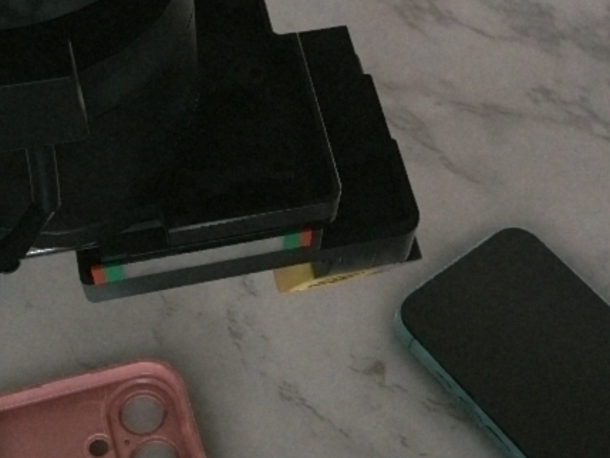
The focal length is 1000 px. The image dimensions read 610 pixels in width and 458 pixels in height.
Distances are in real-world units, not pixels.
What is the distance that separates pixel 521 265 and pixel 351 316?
0.224 feet

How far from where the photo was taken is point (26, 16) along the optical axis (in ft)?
0.442

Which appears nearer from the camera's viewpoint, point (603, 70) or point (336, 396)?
point (336, 396)

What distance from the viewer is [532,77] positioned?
456 millimetres

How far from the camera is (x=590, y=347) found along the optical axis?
36.3 cm

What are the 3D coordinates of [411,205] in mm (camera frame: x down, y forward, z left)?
(-5, 211, -23)

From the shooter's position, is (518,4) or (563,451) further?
(518,4)

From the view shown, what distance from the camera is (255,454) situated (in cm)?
34.0

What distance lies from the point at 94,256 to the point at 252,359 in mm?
161

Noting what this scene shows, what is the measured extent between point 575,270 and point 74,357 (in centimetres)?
19.5

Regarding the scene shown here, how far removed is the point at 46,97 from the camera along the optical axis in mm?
142

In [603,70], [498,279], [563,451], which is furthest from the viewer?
[603,70]

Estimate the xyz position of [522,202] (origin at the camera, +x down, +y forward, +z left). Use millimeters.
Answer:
(-11, 413, -90)

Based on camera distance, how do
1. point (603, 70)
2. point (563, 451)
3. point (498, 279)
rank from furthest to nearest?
point (603, 70) → point (498, 279) → point (563, 451)

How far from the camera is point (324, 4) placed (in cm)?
47.1

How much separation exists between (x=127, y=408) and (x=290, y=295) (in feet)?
0.243

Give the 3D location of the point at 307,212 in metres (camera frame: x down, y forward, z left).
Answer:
(-0.003, 0.192, -0.001)

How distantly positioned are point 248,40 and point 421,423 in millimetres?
184

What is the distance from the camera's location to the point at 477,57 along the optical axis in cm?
46.0

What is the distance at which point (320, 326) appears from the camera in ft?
1.217

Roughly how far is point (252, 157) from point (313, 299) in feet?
0.600

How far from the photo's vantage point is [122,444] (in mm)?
336
